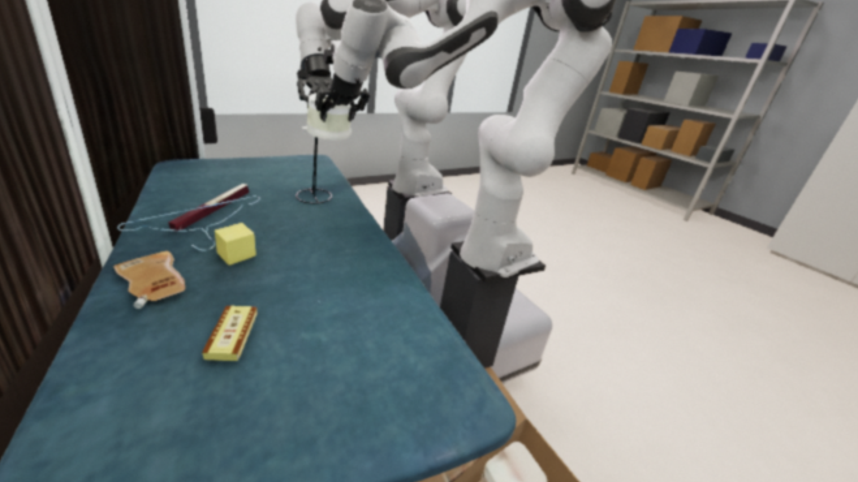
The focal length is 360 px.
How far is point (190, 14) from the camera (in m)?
2.280
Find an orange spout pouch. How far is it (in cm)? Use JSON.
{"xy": [162, 276], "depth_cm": 80.0}
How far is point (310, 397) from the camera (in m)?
0.591
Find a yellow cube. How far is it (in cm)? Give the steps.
Position in the image: (237, 235)
Endpoints: (217, 248), (254, 238)
Span in the image = sqrt((254 - 217)**2 + (248 - 238)**2) = 38 px
True span ~ 9.7 cm
Distance from the camera = focal length * true span / span in the image = 360 * 9.7 / 38 = 91.9 cm
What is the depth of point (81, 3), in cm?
123.0
